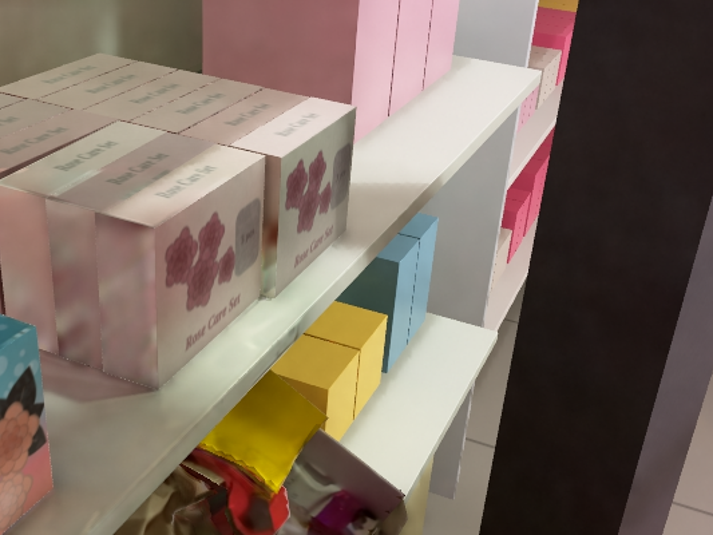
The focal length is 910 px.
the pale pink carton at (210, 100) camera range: 28.5 inches
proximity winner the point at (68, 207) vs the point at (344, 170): the point at (68, 207)
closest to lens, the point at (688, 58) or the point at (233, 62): the point at (688, 58)
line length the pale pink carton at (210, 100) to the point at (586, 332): 14.9 inches
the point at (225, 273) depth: 24.3 inches
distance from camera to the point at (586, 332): 31.6 inches
